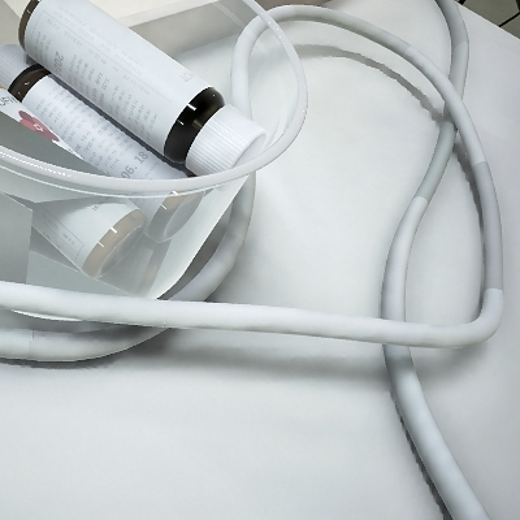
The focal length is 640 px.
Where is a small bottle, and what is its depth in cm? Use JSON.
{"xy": [74, 26], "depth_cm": 18.0}
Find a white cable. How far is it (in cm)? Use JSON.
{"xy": [416, 423], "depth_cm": 20.0}
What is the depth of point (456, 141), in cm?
32.8
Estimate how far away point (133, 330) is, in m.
0.19
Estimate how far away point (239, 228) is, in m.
0.21
